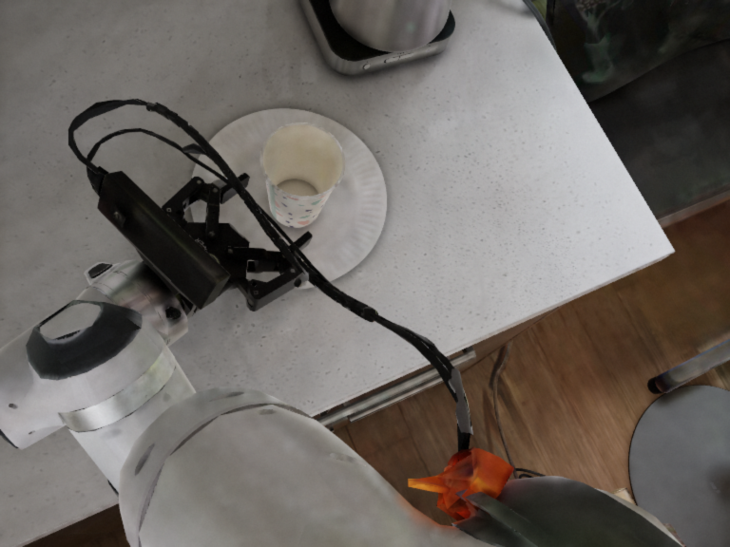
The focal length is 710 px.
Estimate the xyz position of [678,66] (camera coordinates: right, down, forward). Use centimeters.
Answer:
(66.5, -44.1, 151.9)

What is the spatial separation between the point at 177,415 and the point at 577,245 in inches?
25.59

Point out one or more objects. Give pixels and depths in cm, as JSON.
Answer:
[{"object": "white speckled paper cup", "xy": [292, 192], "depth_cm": 83.8}]

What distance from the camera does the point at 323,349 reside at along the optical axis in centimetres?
79.2

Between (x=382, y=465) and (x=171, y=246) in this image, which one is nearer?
(x=171, y=246)

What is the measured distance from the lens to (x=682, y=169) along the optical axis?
1.431 metres

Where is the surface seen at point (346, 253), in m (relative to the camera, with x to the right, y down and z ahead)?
(-0.021, -0.024, 0.823)

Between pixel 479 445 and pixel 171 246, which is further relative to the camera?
pixel 479 445

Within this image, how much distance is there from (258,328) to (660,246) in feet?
1.696

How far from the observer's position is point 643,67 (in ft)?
4.683

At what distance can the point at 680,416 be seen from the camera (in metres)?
1.805

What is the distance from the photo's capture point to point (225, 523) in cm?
28.1

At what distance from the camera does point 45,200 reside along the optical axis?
2.607ft

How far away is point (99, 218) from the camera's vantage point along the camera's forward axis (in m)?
0.798

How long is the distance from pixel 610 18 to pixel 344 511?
4.146 feet

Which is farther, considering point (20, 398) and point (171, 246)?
point (171, 246)

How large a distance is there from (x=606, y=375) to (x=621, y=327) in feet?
0.467

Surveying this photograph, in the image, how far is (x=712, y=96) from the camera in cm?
150.7
